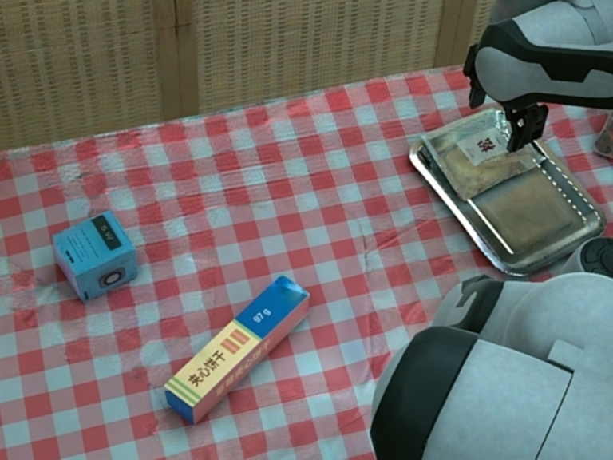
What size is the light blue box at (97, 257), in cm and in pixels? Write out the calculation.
Actual size: about 9.6 cm
Edge pixels: (79, 222), (113, 288)
Size in the image = sqrt((113 - 79)^2 + (288 - 222)^2) = 74 px
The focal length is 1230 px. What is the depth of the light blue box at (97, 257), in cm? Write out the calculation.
Distance = focal length * actual size / size in the image = 1230 * 9.6 / 74 = 159.6 cm
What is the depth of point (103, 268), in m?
1.541
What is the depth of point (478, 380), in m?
0.759
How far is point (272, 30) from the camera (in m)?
2.115
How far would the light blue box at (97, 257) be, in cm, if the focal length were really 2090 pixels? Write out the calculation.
Distance = focal length * actual size / size in the image = 2090 * 9.6 / 74 = 271.1 cm
